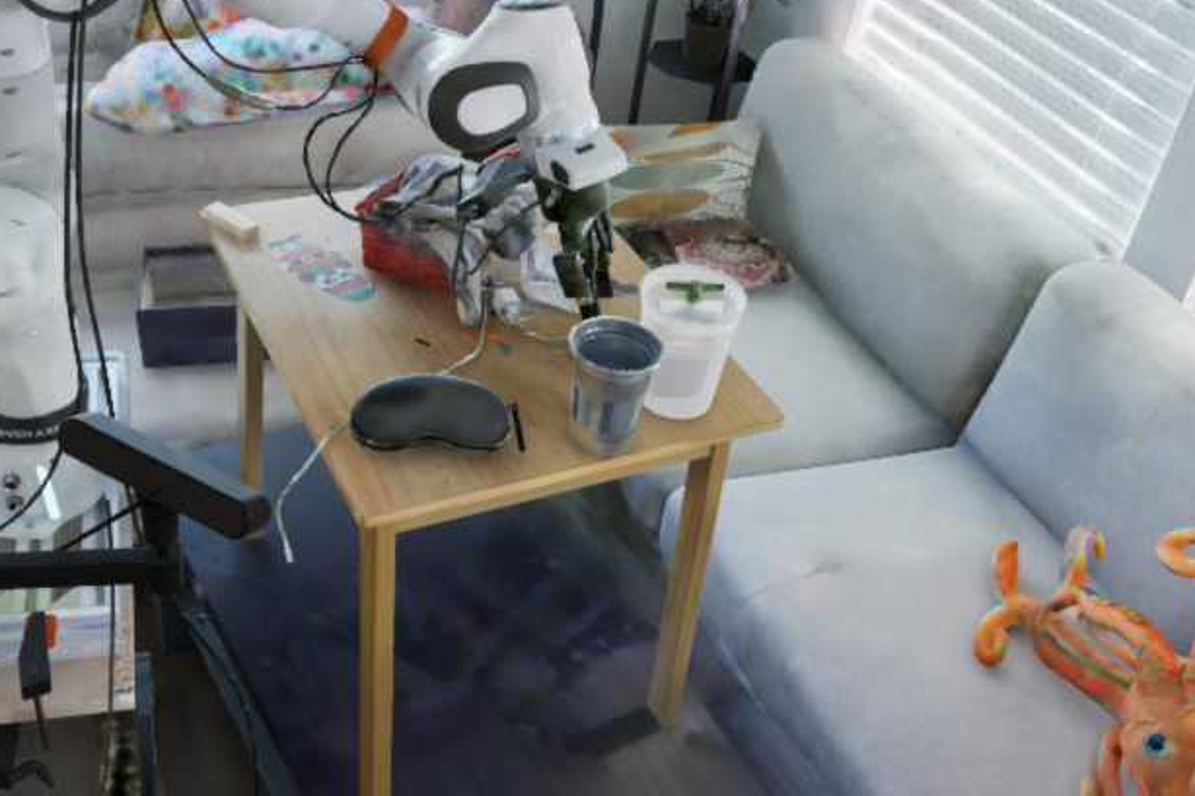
the metallic tumbler @ (621,364) / the black glasses case @ (444,413) larger: black glasses case
3D distance between the black glasses case @ (444,413) and the metallic tumbler @ (621,364) (m): 0.2
